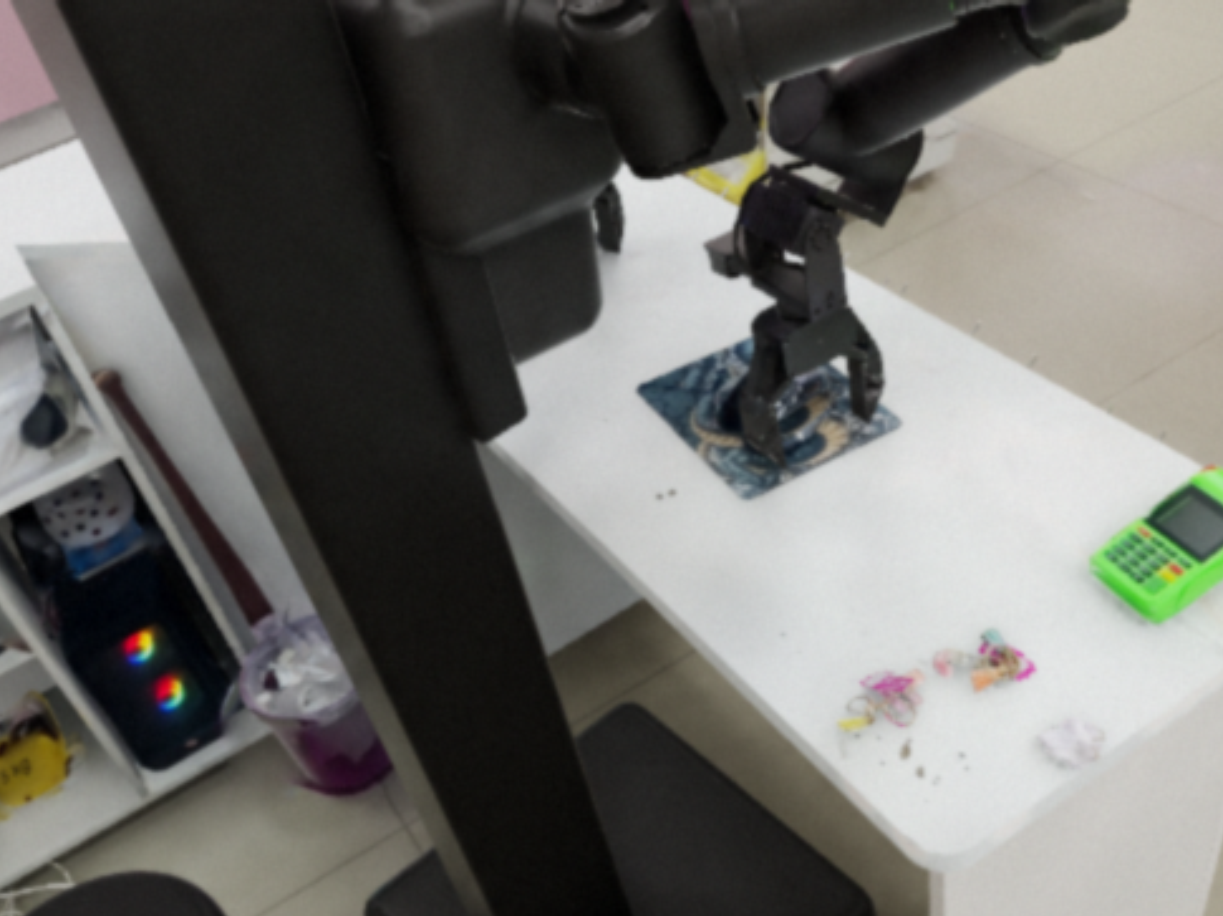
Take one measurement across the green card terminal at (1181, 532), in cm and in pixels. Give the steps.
Actual size ~ 8.3 cm
Edge pixels: (1158, 502), (1220, 582)
Size in the image = sqrt((1220 - 1158)**2 + (582 - 502)**2) = 101 px
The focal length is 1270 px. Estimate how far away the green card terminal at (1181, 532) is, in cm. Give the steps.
Distance from the camera = focal length * actual size / size in the image = 1270 * 8.3 / 101 = 104.4 cm
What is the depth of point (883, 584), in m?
1.111
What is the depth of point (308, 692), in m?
2.258
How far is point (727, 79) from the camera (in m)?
0.876
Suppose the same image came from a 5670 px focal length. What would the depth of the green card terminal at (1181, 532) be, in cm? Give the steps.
Distance from the camera = focal length * actual size / size in the image = 5670 * 8.3 / 101 = 466.0 cm
